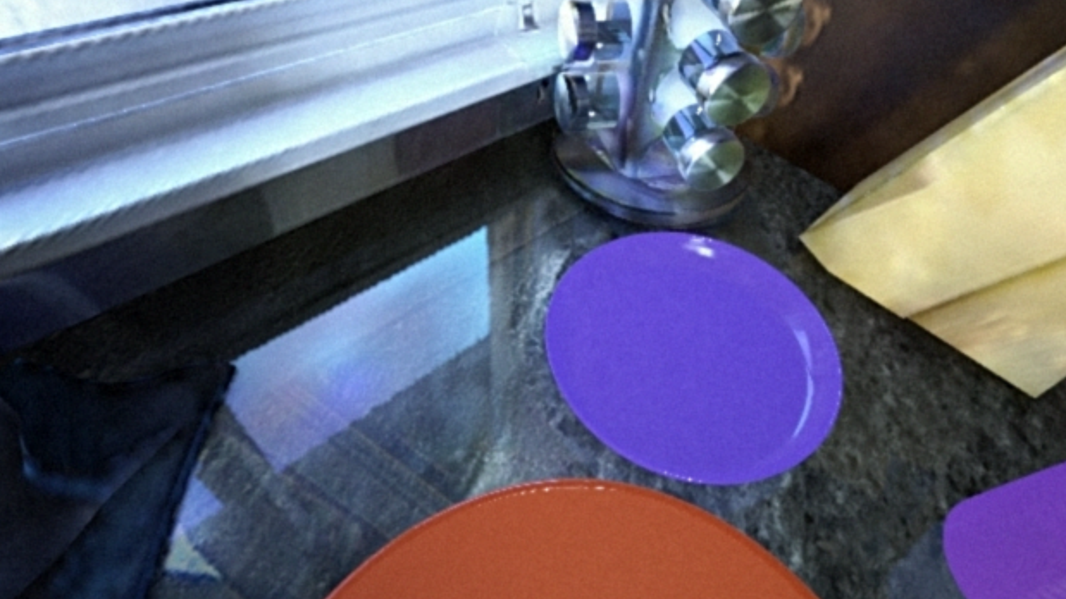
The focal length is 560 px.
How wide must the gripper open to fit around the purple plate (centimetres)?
18.6 cm.
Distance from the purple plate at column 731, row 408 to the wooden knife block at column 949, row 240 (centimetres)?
17.5 cm.
